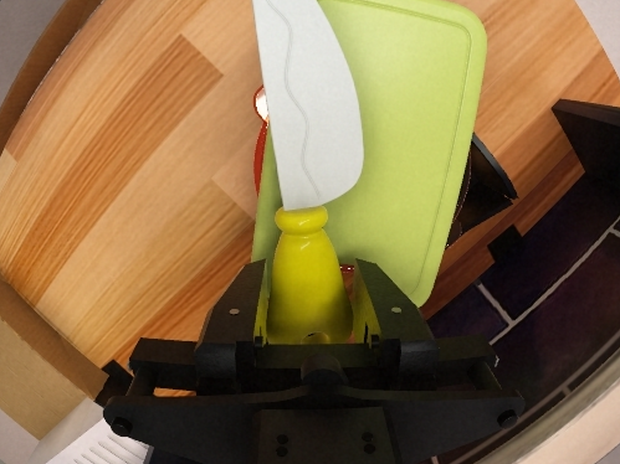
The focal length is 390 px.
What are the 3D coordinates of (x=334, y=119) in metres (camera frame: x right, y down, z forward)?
(0.008, -0.034, 0.114)

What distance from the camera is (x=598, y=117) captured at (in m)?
0.147

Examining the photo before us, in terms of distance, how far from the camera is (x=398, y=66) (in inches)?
4.98

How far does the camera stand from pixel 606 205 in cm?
17.1

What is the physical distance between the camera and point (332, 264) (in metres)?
0.126

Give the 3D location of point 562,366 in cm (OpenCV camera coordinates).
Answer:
(10.8, 5.9, 13.6)

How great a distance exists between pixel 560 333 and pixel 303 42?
160mm

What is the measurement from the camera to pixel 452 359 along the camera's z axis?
0.317 ft

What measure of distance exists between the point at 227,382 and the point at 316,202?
0.200ft

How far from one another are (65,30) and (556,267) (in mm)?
282

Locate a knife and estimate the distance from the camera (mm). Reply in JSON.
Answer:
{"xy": [316, 75], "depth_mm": 108}

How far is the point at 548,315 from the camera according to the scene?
16.1 centimetres

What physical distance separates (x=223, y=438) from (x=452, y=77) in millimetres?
135

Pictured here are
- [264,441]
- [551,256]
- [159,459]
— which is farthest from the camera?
[159,459]

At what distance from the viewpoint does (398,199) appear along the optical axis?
0.471ft

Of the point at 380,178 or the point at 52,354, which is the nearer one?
the point at 380,178

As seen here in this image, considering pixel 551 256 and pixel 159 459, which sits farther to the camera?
pixel 159 459

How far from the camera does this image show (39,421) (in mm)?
403
